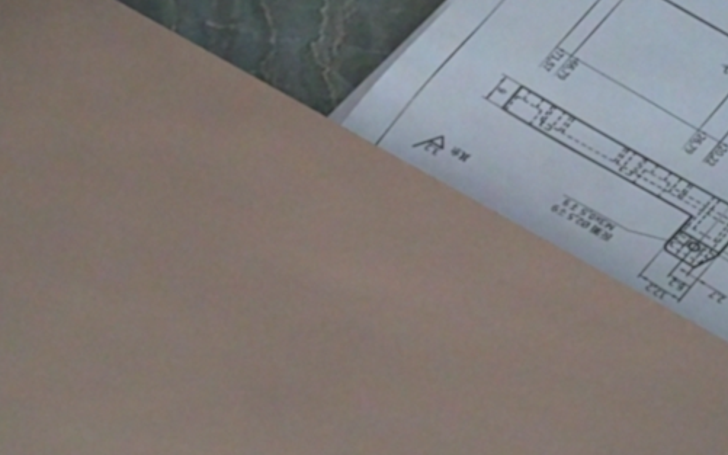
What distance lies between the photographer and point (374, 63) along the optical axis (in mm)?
1585

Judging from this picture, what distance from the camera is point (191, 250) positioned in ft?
4.953

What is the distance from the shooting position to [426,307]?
4.920 feet

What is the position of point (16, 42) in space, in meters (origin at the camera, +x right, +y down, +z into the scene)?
(-0.090, -0.048, 1.545)

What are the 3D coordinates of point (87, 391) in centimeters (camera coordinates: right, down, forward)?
(-6.9, 4.1, 148.7)

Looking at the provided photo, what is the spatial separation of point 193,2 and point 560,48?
99 mm

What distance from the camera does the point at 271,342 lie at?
1.495m

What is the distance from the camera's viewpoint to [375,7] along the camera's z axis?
159.6cm

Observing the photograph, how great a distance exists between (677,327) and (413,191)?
0.256 ft

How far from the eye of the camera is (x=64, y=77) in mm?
1539

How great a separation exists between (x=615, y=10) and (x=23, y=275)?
18.8 cm

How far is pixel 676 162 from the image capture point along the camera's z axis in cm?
156.3

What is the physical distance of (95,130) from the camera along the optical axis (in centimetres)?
153.0

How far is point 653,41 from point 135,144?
0.150 meters

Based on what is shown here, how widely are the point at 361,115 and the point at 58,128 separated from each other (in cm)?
8.6

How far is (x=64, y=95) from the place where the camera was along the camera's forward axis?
1.536m

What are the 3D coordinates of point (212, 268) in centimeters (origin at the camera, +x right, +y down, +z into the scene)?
(-3.8, 1.0, 150.7)
